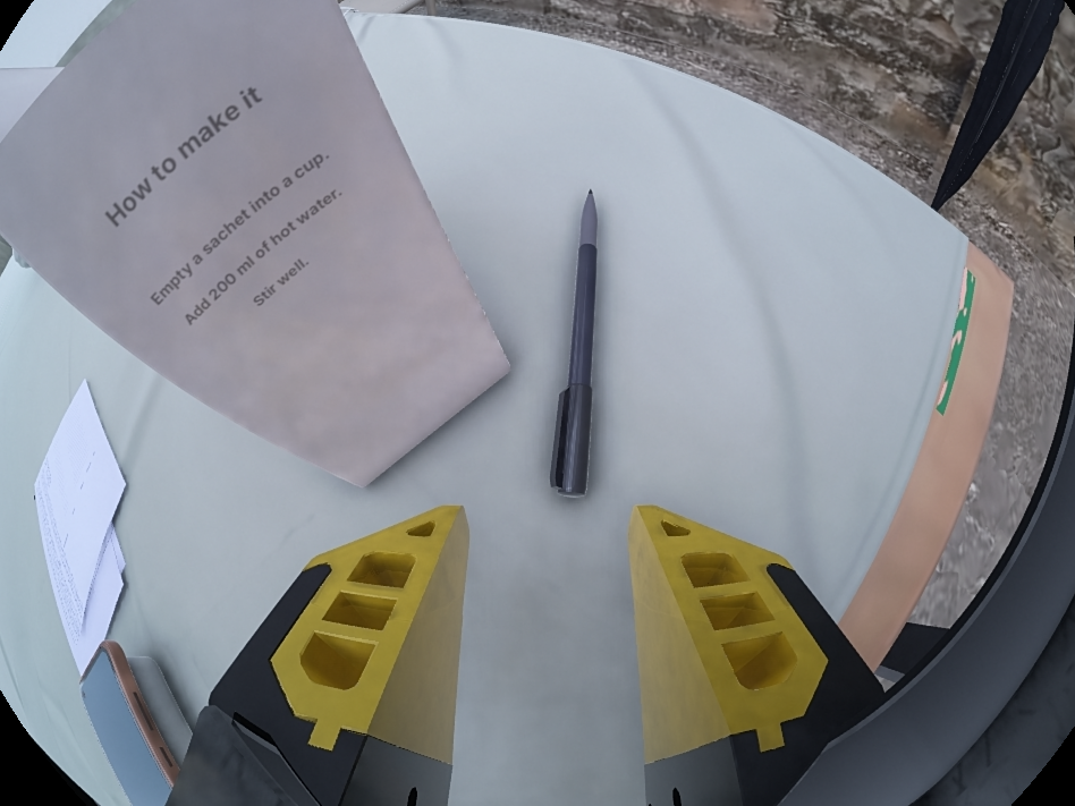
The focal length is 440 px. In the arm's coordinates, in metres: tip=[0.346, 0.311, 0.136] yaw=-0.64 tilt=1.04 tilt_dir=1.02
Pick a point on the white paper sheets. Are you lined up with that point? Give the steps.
White paper sheets: pixel (86, 531)
Spot straight below the gripper: (571, 529)
Error right in the image ≈ -0.348 m
Error up in the image ≈ -0.043 m
Image right, in the arm's axes = (cos(yaw), sin(yaw)) = (cos(-0.64), sin(-0.64)) = (0.802, -0.597)
Image up, in the arm's axes = (-sin(yaw), cos(yaw)) = (0.597, 0.802)
Move = error right × image right + error up × image up = -0.348 × (0.802, -0.597) + (-0.043) × (0.597, 0.802) = (-0.305, 0.173) m
Target = tip + move = (0.346, 0.311) + (-0.305, 0.173) = (0.041, 0.484) m
Length of the move = √((-0.305)² + 0.173²) = 0.351 m
Lined up (within 0.02 m)? 0.351 ≥ 0.02, so no
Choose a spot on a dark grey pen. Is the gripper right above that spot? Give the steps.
Dark grey pen: pixel (575, 400)
Spot straight below the gripper: (571, 529)
Error right in the image ≈ 0.004 m
Error up in the image ≈ 0.045 m
Image right, in the arm's axes = (cos(yaw), sin(yaw)) = (cos(-0.64), sin(-0.64)) = (0.802, -0.597)
Image up, in the arm's axes = (-sin(yaw), cos(yaw)) = (0.597, 0.802)
Move = error right × image right + error up × image up = 0.004 × (0.802, -0.597) + 0.045 × (0.597, 0.802) = (0.030, 0.034) m
Target = tip + move = (0.346, 0.311) + (0.030, 0.034) = (0.376, 0.345) m
Length of the move = √(0.030² + 0.034²) = 0.045 m
Lined up (within 0.02 m)? 0.045 ≥ 0.02, so no
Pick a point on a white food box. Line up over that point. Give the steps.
White food box: pixel (257, 274)
Spot straight below the gripper: (571, 529)
Error right in the image ≈ -0.050 m
Error up in the image ≈ 0.040 m
Image right, in the arm's axes = (cos(yaw), sin(yaw)) = (cos(-0.64), sin(-0.64)) = (0.802, -0.597)
Image up, in the arm's axes = (-sin(yaw), cos(yaw)) = (0.597, 0.802)
Move = error right × image right + error up × image up = -0.050 × (0.802, -0.597) + 0.040 × (0.597, 0.802) = (-0.016, 0.062) m
Target = tip + move = (0.346, 0.311) + (-0.016, 0.062) = (0.330, 0.373) m
Length of the move = √((-0.016)² + 0.062²) = 0.064 m
Lined up to begin with (within 0.02 m)? 0.064 ≥ 0.02, so no
